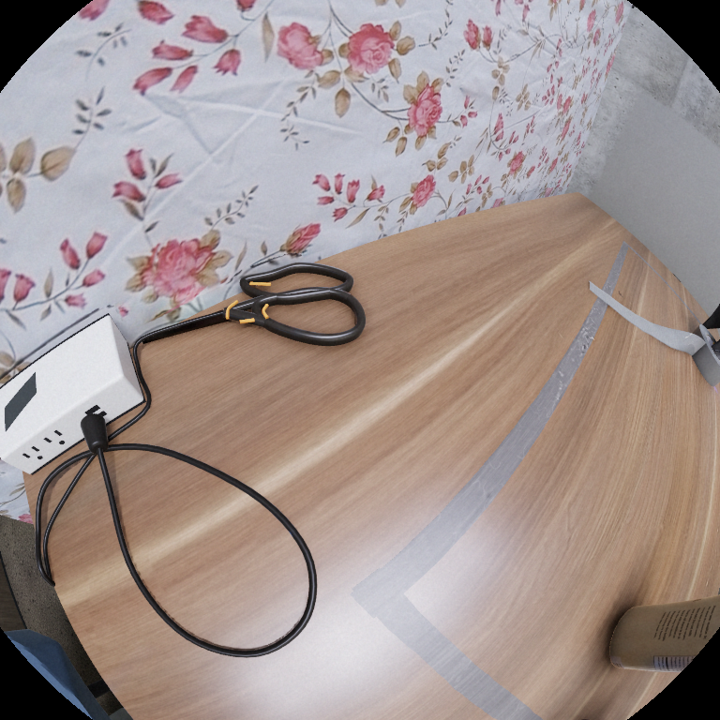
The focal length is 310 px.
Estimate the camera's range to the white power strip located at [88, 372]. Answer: 6.5 inches from the camera.
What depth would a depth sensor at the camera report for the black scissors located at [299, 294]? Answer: The black scissors located at [299, 294] sits about 10.7 inches away.
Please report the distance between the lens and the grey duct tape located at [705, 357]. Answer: It's about 13.5 inches away.
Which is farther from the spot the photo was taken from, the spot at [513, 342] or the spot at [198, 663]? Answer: That would be the spot at [513, 342].
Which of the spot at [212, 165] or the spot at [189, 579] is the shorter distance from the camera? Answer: The spot at [189, 579] is the nearer one.
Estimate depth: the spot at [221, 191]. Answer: I'd estimate 7.7 inches.
